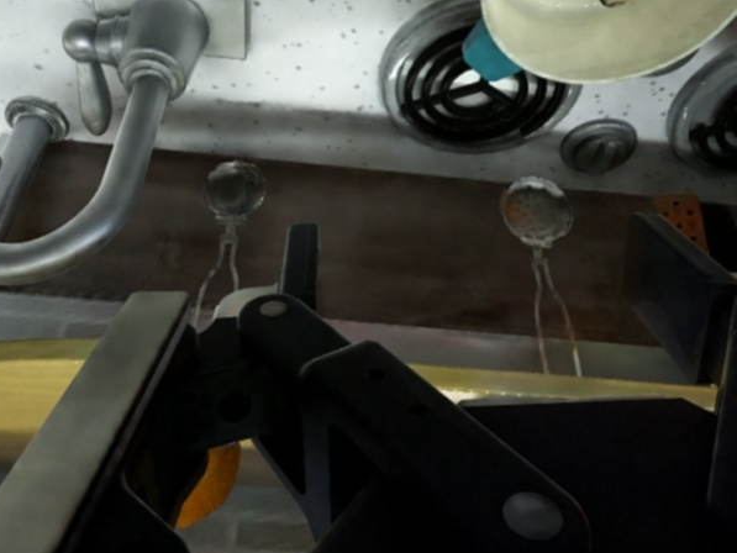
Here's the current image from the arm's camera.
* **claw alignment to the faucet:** 13 cm left; 2 cm up.
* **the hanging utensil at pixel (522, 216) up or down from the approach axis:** Down.
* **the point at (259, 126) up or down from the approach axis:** Down.
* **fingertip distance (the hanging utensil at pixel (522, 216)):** 28 cm.
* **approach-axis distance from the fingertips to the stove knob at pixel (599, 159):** 30 cm.
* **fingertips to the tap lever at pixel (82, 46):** 17 cm left; 1 cm up; 23 cm forward.
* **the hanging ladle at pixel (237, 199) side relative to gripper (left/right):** Left.
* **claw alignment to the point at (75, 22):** 18 cm left; 2 cm up.
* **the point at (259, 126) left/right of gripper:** Left.
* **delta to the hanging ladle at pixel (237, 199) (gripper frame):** 9 cm left; 9 cm down; 25 cm forward.
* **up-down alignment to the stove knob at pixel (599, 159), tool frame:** 8 cm down.
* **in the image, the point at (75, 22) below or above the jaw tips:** Above.
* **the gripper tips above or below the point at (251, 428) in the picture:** Above.
